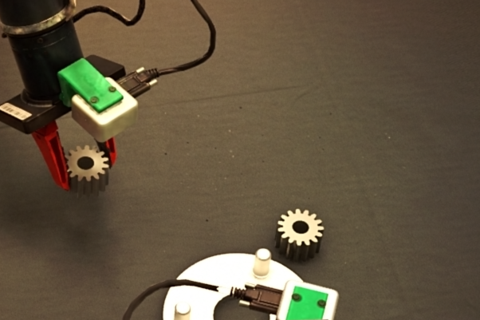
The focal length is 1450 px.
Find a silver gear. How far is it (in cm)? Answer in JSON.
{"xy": [81, 166], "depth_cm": 131.0}
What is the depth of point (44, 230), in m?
1.34
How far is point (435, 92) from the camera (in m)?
1.45
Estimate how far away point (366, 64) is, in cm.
147.2
